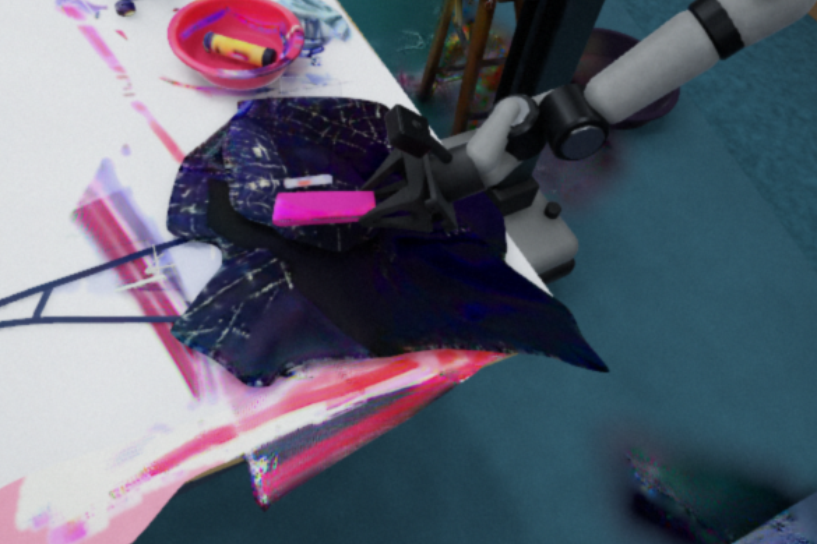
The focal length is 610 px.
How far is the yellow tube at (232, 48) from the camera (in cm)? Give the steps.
Physical size ≈ 8.7 cm
Endpoints: (204, 40), (262, 57)
Size in pixels = √((262 − 204)² + (57 − 40)²) = 60 px
Depth = focal length × physical size ÷ size in pixels = 610 × 8.7 ÷ 60 = 88.5 cm
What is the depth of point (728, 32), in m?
0.56
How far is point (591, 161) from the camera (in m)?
2.01
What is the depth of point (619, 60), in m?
0.61
